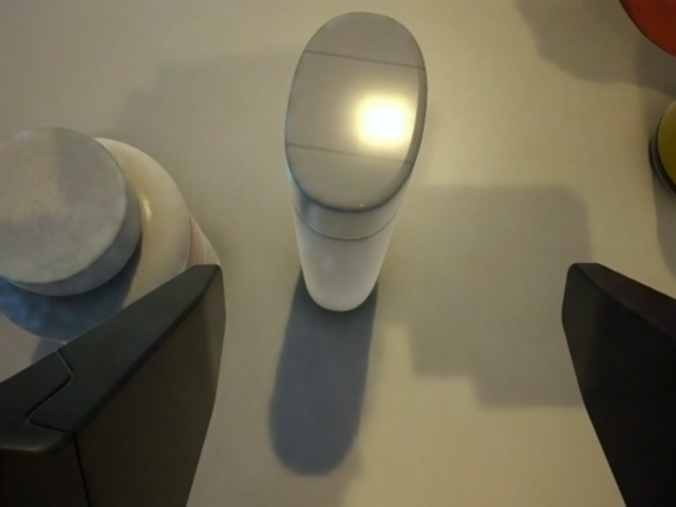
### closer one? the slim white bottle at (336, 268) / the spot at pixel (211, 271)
spot at pixel (211, 271)

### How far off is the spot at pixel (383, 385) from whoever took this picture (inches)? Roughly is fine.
10

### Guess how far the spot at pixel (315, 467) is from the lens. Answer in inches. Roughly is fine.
10

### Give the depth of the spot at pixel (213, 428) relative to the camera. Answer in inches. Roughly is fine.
10

